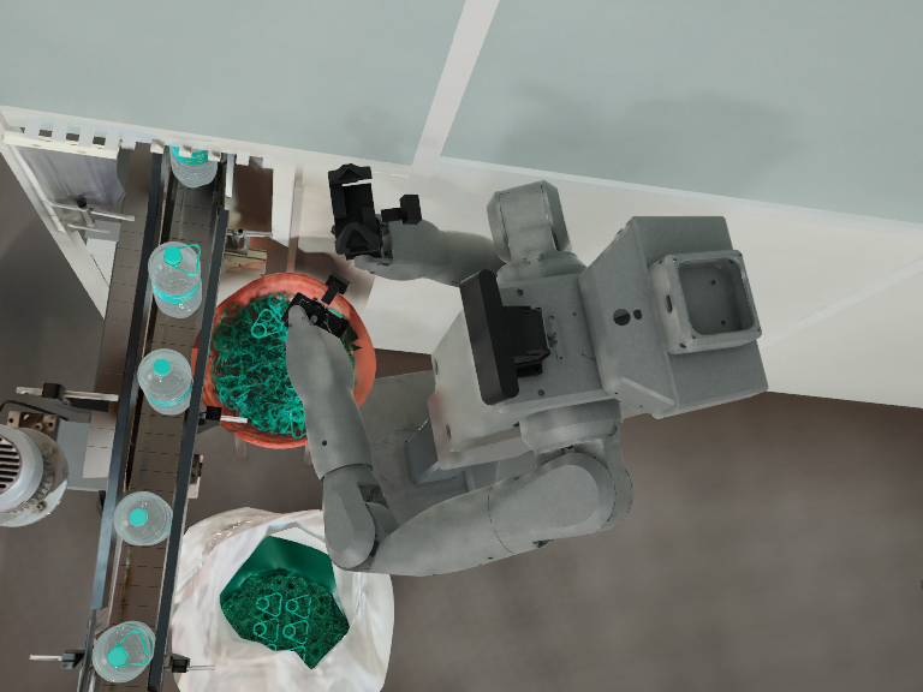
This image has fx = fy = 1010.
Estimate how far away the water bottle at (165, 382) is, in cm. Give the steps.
Actual size: about 9.3 cm
Edges: (144, 393), (190, 370)
Size in the image = sqrt((190 - 144)^2 + (393 - 370)^2) = 51 px
Depth = focal length * actual size / size in the image = 1010 * 9.3 / 51 = 184.2 cm
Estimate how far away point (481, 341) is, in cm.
132.9
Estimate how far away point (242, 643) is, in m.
2.470
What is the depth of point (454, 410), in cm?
169.0
